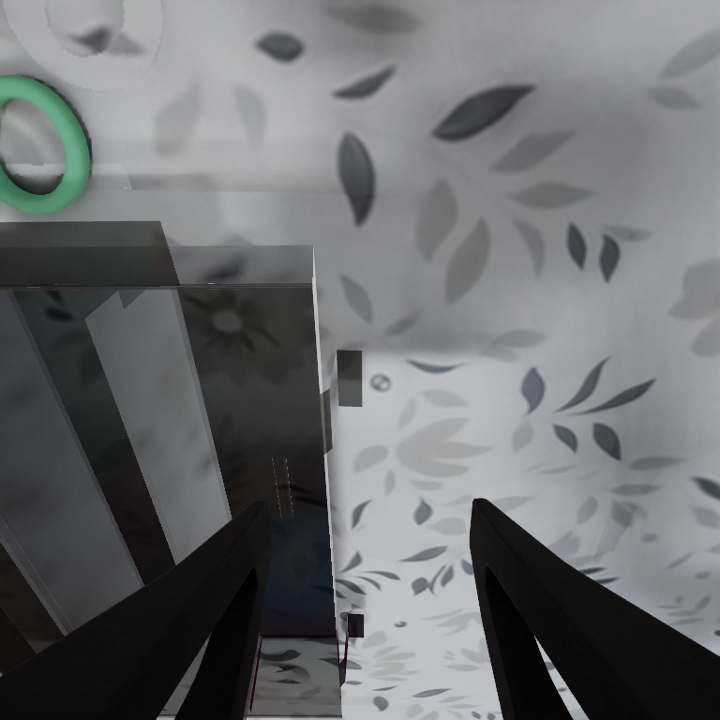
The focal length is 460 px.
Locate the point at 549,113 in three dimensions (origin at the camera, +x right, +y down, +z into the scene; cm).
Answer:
(6.3, -8.2, 15.4)

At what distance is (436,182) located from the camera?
0.166m

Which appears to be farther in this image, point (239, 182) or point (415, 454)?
point (415, 454)

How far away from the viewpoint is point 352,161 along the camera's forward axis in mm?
162

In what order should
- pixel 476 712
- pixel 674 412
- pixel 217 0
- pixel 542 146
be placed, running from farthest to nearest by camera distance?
pixel 476 712 → pixel 674 412 → pixel 542 146 → pixel 217 0

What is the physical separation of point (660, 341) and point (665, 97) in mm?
97

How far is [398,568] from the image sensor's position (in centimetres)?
29.0

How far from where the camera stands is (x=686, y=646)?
54 mm

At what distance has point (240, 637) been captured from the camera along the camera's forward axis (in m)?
0.091

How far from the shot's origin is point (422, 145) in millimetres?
160

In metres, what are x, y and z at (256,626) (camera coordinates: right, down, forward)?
(-0.022, 0.056, 0.098)

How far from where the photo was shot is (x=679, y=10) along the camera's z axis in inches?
5.50

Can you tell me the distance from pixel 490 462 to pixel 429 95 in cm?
17.2

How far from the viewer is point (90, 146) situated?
0.160 metres

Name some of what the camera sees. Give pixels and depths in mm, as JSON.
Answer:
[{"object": "green hair tie", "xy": [73, 172], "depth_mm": 156}]

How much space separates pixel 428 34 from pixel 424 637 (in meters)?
0.358

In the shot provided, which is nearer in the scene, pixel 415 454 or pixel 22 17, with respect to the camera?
pixel 22 17

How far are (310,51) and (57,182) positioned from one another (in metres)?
0.101
